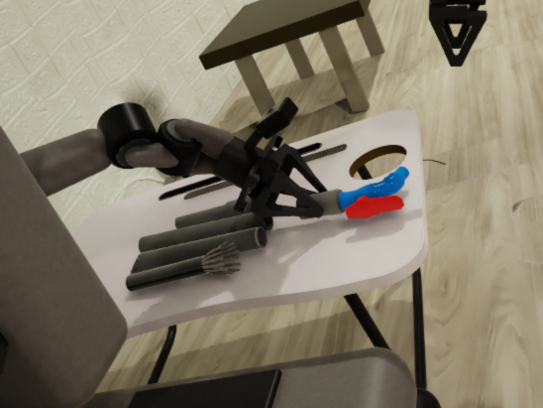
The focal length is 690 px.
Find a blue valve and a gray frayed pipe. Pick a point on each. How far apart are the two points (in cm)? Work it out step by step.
Blue valve: at (372, 200), depth ≈ 81.6 cm
Gray frayed pipe: at (183, 271), depth ≈ 87.4 cm
Offset across the image ≈ 25.5 cm
Depth offset = 87.4 − 81.6 = 5.8 cm
Distance = √(offset across the image² + depth offset²) = √(25.5² + 5.8²) = 26.2 cm
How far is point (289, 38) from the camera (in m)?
1.801
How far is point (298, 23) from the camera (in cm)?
177.7
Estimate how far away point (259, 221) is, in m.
0.913
